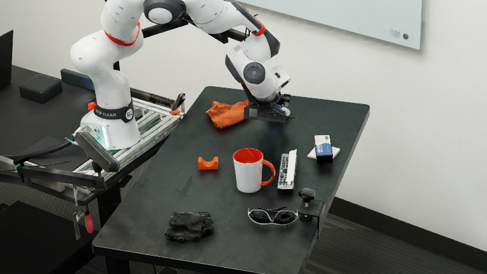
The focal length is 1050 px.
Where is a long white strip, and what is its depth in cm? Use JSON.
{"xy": [291, 169], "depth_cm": 322.5}
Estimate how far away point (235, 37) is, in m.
3.597
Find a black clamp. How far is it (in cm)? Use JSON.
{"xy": [307, 214], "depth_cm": 298.8}
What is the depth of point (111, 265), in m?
3.736
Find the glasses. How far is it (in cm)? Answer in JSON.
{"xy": [290, 215], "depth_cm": 301.4}
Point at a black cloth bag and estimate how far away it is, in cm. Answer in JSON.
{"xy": [186, 230], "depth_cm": 297.9}
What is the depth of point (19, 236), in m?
4.115
